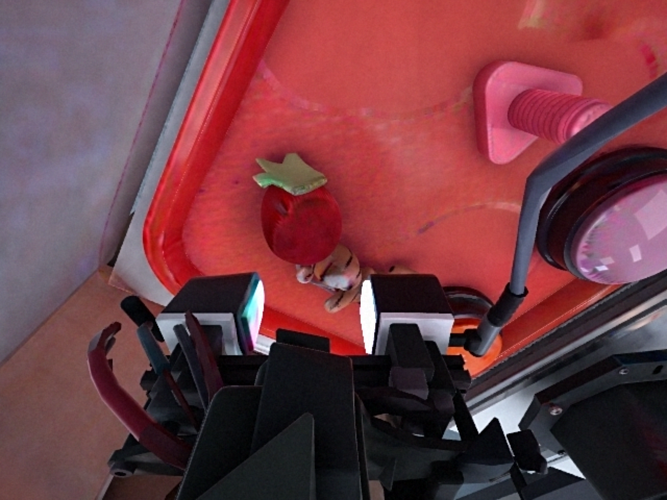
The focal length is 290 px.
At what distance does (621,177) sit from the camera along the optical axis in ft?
0.520

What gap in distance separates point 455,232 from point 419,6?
5.05 inches

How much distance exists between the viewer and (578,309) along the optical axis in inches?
9.01

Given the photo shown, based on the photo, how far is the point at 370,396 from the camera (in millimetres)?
75

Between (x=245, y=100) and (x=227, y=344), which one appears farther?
(x=245, y=100)

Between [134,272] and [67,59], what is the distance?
0.165 meters

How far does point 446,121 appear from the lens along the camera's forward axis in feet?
0.523

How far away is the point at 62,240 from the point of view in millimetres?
141

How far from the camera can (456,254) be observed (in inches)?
8.33

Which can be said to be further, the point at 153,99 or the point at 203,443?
the point at 153,99

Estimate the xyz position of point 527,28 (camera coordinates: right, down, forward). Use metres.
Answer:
(0.092, -0.104, 0.137)

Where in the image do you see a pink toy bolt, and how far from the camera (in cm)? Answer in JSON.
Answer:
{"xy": [529, 92], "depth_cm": 13.6}

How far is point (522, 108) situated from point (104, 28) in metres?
0.165

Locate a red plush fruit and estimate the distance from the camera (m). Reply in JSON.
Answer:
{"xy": [296, 234], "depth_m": 0.142}

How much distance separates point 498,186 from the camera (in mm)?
183

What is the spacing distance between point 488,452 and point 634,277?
18.8cm

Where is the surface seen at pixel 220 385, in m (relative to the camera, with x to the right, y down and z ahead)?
(-0.025, 0.030, 0.065)

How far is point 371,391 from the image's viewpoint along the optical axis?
0.250 feet

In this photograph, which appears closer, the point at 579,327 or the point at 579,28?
the point at 579,28
